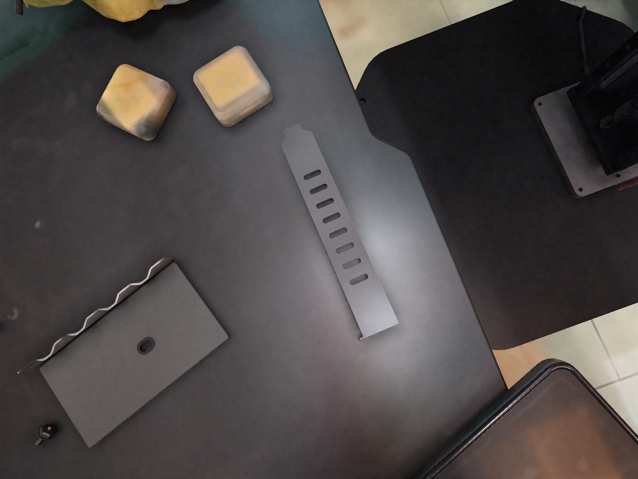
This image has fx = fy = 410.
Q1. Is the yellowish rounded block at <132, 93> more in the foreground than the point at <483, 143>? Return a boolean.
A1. True

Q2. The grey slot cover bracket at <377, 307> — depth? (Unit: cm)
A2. 20.1 cm

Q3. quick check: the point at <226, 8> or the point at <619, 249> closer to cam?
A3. The point at <226, 8>

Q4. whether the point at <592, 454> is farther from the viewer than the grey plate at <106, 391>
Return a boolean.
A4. False

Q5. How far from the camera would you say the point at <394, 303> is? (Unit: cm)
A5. 21.1 cm

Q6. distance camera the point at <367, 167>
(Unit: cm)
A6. 22.1 cm

